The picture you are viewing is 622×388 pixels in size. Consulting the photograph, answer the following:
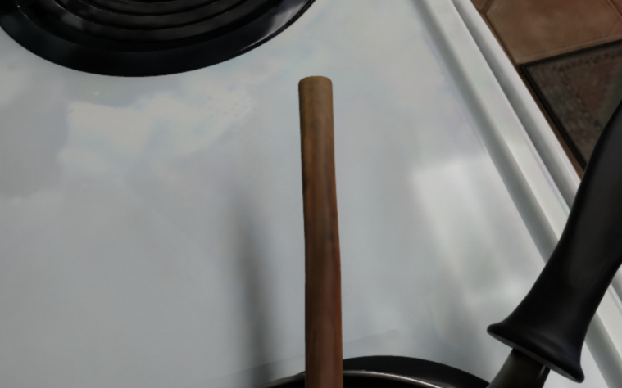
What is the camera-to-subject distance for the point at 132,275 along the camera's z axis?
30.2 cm

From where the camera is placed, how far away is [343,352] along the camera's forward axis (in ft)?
0.920

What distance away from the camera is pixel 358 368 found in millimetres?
272

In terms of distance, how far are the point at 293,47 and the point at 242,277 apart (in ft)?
0.508

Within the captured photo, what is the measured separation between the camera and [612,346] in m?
0.274

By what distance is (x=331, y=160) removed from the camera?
0.800ft

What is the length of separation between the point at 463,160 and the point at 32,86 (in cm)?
25.8

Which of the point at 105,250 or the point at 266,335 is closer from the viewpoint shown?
the point at 266,335

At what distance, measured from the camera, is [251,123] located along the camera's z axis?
348 millimetres

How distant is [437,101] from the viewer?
35.4cm

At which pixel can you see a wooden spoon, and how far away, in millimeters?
(320, 268), 228 millimeters

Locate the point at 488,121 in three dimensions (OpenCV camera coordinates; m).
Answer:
(0.100, -0.041, 0.340)

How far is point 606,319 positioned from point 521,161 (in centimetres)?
9.1

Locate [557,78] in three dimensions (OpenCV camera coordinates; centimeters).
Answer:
(61.6, -28.9, 150.6)

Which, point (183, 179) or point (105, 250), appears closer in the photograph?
point (105, 250)

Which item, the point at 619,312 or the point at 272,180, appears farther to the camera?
the point at 272,180

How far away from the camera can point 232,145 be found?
1.117 feet

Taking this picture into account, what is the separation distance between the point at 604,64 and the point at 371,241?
1.455 m
